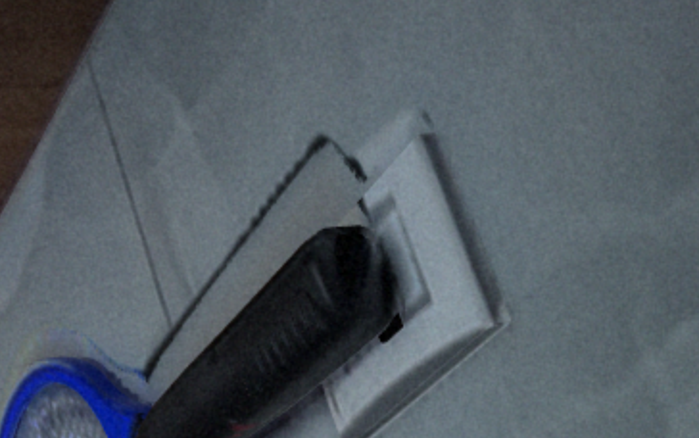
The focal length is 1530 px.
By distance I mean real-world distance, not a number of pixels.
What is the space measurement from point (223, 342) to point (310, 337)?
3.04 inches

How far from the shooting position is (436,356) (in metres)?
0.551

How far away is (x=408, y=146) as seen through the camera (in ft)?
1.826

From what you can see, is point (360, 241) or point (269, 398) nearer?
point (360, 241)

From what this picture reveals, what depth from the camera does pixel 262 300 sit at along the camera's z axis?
0.599 metres

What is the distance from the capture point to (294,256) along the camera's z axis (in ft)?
1.885

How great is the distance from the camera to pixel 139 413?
75.2 centimetres

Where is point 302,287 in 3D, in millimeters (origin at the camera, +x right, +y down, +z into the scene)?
(-17, 25, 570)

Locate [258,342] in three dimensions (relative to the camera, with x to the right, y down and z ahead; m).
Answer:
(-0.036, 0.049, 0.606)

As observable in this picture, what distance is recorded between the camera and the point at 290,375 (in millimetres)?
590

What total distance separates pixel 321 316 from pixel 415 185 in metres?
0.059

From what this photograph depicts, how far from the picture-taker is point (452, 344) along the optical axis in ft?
1.781

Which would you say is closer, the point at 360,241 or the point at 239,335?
the point at 360,241

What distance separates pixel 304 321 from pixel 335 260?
0.029 m

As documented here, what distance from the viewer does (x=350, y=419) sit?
23.76 inches

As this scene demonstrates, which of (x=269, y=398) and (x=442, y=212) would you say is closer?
(x=442, y=212)

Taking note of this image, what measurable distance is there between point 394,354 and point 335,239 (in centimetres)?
5.0
